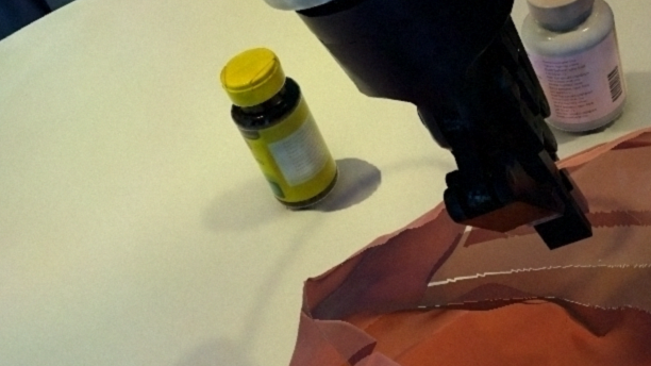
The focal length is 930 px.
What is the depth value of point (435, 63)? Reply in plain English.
The depth is 33.6 cm.

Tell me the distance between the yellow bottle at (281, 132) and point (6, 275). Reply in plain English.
I'd say 26.7 cm.

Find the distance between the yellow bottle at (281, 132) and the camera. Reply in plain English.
60.3 cm.

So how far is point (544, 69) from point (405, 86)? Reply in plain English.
Roughly 25.9 cm.

